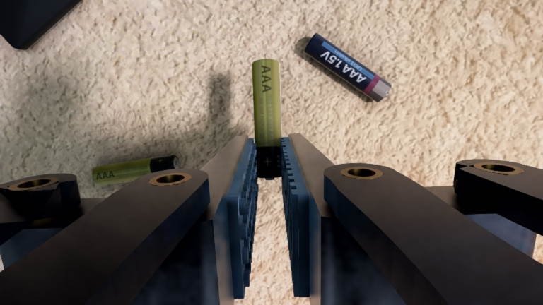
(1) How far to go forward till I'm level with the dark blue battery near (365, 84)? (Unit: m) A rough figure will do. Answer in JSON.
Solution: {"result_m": 0.03}
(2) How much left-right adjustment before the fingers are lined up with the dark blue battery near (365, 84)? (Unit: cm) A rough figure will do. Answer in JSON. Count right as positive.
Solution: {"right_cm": 4}
